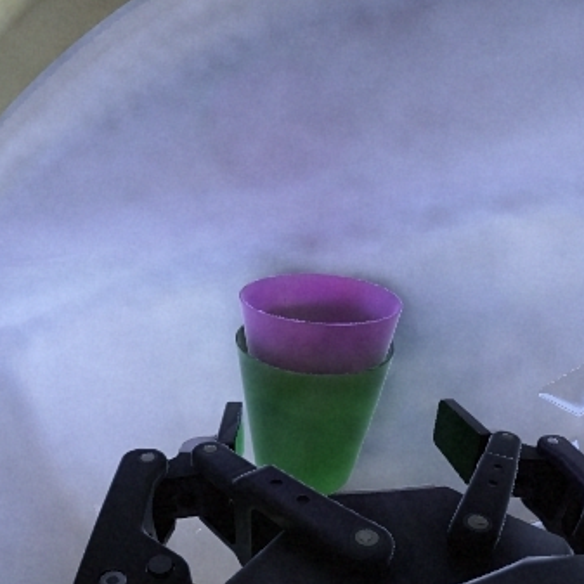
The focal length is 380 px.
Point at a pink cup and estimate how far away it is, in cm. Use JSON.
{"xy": [317, 305], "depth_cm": 21.2}
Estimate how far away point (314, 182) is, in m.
0.135
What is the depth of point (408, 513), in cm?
8.1
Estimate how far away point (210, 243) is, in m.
0.201
